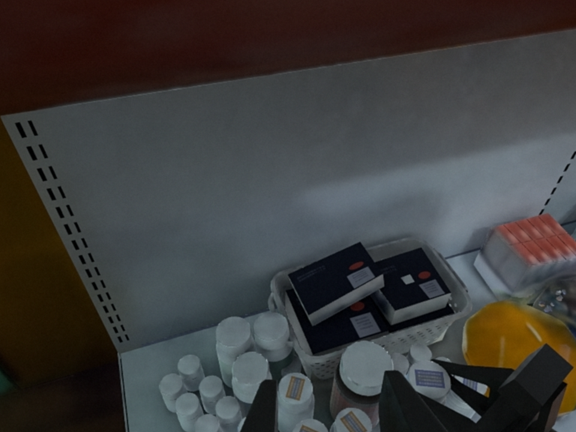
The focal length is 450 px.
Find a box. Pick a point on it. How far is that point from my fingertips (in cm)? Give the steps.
Where the fingertips would meet: pixel (328, 391), depth ≈ 10.1 cm
Box: pixel (336, 271), depth ≈ 58.6 cm
Ahead = object depth - fingertip depth = 58.6 - 10.1 = 48.5 cm
Right of the fingertips ≈ 5.1 cm
Down from the fingertips ≈ 0.9 cm
Total distance = sqrt(ahead^2 + right^2 + down^2) = sqrt(48.5^2 + 5.1^2 + 0.9^2) = 48.8 cm
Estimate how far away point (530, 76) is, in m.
0.54
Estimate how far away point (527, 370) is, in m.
0.30
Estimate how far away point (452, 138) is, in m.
0.57
